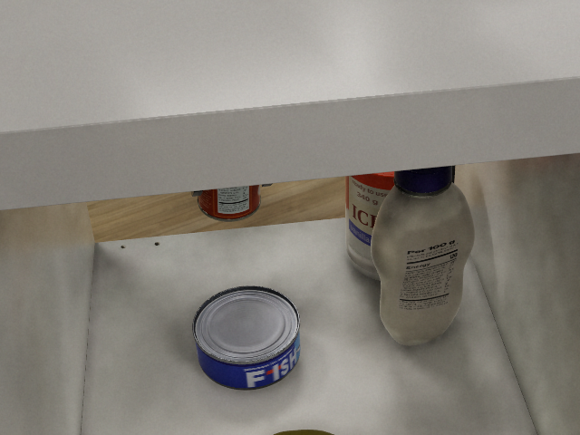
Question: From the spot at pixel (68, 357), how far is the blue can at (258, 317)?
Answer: Best guess: 152 mm.

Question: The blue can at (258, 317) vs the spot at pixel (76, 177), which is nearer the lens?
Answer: The spot at pixel (76, 177), it seems.

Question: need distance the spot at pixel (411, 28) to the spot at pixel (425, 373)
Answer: 399 mm or so.

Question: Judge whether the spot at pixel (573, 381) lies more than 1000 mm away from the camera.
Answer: No.

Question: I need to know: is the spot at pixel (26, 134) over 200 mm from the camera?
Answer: Yes.

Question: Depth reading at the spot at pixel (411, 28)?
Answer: About 451 mm from the camera.

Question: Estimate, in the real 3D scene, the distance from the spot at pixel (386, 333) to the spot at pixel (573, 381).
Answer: Around 209 mm, point to point.

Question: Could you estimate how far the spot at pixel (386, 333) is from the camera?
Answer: That's 825 mm.

